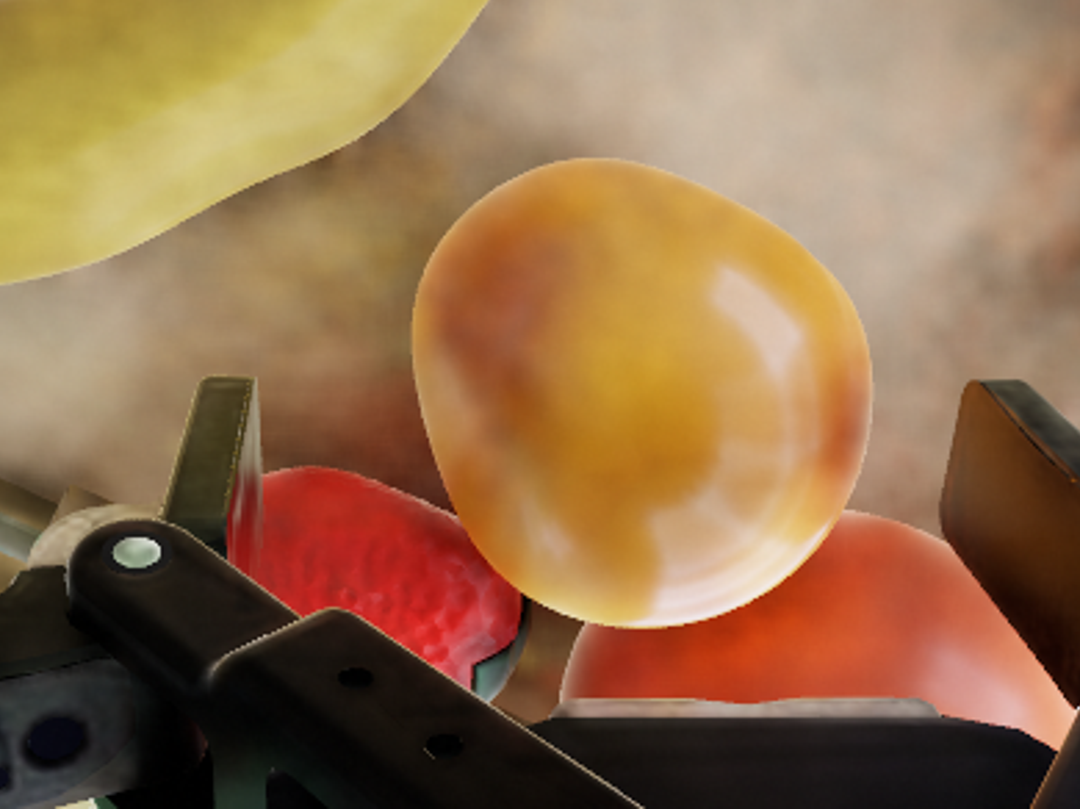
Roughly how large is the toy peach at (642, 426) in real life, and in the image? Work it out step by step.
Actual size ~ 5.6 cm
Opposite edges: (642, 164), (642, 628)
Apparent size = 628 - 164 = 464 px
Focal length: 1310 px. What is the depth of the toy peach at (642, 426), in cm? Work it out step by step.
Distance from the camera = focal length * actual size / apparent size = 1310 * 5.6 / 464 = 15.8 cm
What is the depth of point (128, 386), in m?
0.210
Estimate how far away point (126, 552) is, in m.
0.113
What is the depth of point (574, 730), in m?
0.098
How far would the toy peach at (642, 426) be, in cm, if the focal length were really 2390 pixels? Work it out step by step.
Distance from the camera = focal length * actual size / apparent size = 2390 * 5.6 / 464 = 28.8 cm
